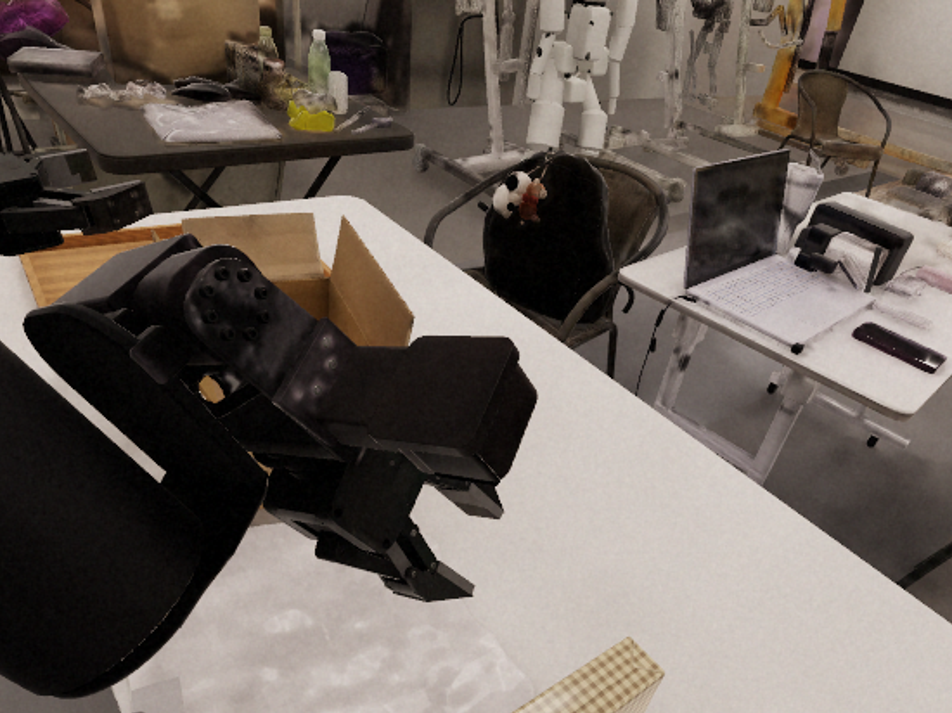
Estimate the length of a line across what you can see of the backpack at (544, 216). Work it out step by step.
True size ~ 39.4 cm
Endpoints: (539, 152), (552, 318)
Size in pixels = sqrt((552 - 539)**2 + (318 - 152)**2) = 167 px
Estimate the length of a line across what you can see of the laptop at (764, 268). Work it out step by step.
True size ~ 36.9 cm
Endpoints: (705, 166), (806, 340)
Size in pixels = sqrt((806 - 705)**2 + (340 - 166)**2) = 201 px
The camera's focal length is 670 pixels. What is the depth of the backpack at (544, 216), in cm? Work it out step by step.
Distance from the camera = focal length * true size / size in pixels = 670 * 39.4 / 167 = 158.1 cm
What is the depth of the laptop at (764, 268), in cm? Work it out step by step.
Distance from the camera = focal length * true size / size in pixels = 670 * 36.9 / 201 = 123.0 cm
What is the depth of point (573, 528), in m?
0.611
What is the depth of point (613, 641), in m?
0.520
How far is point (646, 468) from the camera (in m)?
0.698
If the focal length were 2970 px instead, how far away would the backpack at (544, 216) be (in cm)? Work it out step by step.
Distance from the camera = focal length * true size / size in pixels = 2970 * 39.4 / 167 = 700.7 cm
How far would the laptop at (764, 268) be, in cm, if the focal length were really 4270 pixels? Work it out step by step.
Distance from the camera = focal length * true size / size in pixels = 4270 * 36.9 / 201 = 783.9 cm
